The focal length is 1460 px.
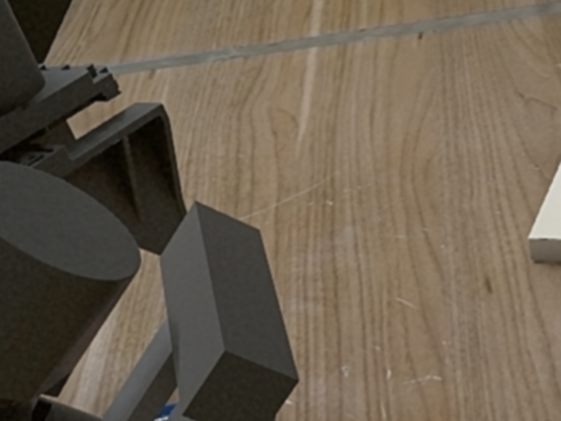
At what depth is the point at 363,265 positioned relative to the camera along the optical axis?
84.0cm

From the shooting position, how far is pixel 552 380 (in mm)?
714

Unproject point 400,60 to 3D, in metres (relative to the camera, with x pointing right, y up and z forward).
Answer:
(0.087, 0.109, 1.067)

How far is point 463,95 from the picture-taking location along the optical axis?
1000mm

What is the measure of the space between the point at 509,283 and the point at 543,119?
189mm

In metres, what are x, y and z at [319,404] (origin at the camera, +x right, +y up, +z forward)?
(0.019, -0.098, 0.737)

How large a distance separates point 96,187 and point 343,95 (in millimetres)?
409

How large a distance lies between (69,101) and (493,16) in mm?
534

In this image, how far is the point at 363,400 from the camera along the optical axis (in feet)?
2.402

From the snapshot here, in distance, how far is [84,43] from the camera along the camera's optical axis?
120.8cm

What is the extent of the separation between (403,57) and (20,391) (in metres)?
0.675

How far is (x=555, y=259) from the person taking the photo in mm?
801

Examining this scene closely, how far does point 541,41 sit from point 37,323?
2.270 feet

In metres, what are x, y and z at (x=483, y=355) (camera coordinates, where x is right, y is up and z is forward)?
(0.104, -0.074, 0.744)

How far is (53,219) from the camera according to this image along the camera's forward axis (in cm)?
44.0

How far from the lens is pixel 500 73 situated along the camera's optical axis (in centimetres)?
101.7

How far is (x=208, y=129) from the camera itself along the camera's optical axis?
1030 millimetres
